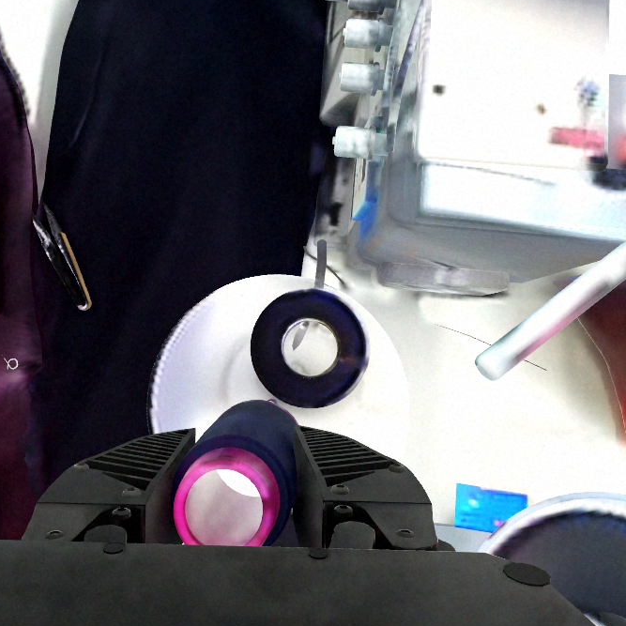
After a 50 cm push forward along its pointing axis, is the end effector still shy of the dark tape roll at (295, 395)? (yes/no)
No
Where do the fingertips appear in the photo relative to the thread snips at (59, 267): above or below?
In the photo, the fingertips are below the thread snips at (59, 267).
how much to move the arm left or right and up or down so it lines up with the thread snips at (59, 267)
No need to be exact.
Needs 18 cm to the left and 7 cm up to point at the thread snips at (59, 267).
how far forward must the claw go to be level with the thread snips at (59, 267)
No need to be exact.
About 36 cm along the axis.
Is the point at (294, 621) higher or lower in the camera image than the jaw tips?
In the camera image, the point at (294, 621) appears lower than the jaw tips.
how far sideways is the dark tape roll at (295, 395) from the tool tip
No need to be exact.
It comes to 3 cm to the right.
